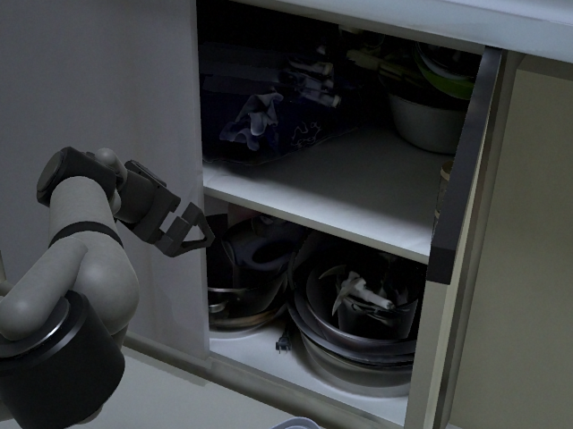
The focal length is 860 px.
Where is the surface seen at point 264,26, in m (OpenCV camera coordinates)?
(-0.037, -0.321, 1.470)

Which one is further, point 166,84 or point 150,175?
point 166,84

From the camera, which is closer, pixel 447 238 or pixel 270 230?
pixel 447 238

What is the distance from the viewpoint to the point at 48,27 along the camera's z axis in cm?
135.4

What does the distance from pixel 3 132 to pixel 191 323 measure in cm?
47.8

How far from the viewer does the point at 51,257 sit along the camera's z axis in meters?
0.64

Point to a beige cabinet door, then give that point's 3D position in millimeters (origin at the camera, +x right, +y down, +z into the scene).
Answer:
[443,294], at (131, 67, 717)

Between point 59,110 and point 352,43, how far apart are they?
51.0 cm

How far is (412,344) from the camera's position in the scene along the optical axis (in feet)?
4.89

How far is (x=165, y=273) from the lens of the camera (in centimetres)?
152.4

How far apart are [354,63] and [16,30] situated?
568 millimetres

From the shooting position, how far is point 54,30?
4.438 ft

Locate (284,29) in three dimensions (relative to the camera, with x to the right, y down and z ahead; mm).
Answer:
(-4, -313, 1461)

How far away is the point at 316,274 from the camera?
1623mm

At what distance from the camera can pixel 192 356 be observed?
1608mm

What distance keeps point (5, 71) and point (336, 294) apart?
2.379 ft

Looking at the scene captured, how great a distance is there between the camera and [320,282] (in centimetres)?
163.5
